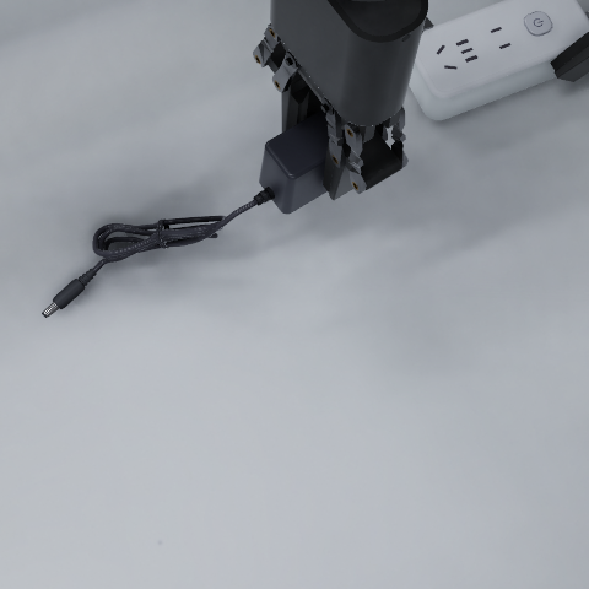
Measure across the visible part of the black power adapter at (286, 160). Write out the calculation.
Physical span ≈ 3.8 cm
Edges: (262, 159), (325, 162)
Span in the image = √((325 − 262)² + (162 − 159)²) = 63 px
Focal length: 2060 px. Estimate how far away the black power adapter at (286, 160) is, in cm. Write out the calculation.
Distance = focal length × physical span ÷ span in the image = 2060 × 3.8 ÷ 63 = 124.3 cm
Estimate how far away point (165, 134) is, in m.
1.312
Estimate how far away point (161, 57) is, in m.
1.335
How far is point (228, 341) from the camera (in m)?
1.256
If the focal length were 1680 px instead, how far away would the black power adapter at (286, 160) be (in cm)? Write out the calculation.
Distance = focal length × physical span ÷ span in the image = 1680 × 3.8 ÷ 63 = 101.3 cm
